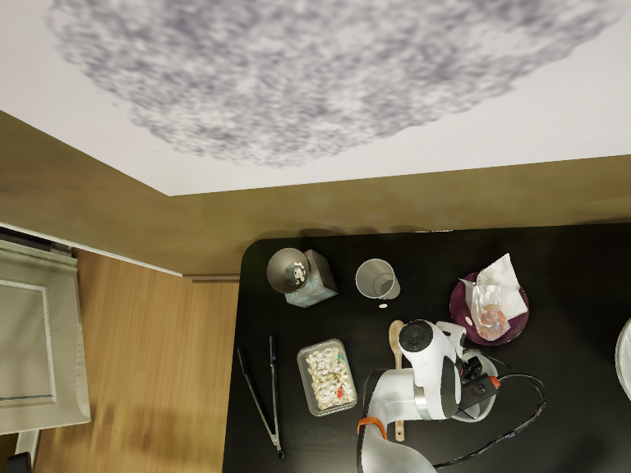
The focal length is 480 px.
Input: In the actual world, the point at x=224, y=319 is how far from the tall grey cup at pixel x=384, y=280? [mm] Leave out the unit.
Output: 1183
Input: How far apart, point to point, are the grey bowl at pixel x=275, y=267 and the clear container at pixel x=333, y=409? [mm] Leave out the unit.
Output: 403
Input: How far is the clear container at pixel x=333, y=409 from me, looking through this camera? [mm] Leave out the unit.
Output: 1247
Input: Could you estimate how far the grey bowl at pixel x=275, y=267 is from the camera? [mm] Leave out the unit.
Output: 1313
Input: Which is the far one, the point at x=218, y=23 or the tall grey cup at pixel x=384, y=280?
Output: tall grey cup at pixel x=384, y=280
Input: Quick sanity check: the point at x=76, y=78 more than 400 millimeters out from the camera?
Output: Yes.
Input: quick check: the point at x=571, y=446 or the point at x=355, y=9 closer to cam?
Output: point at x=355, y=9
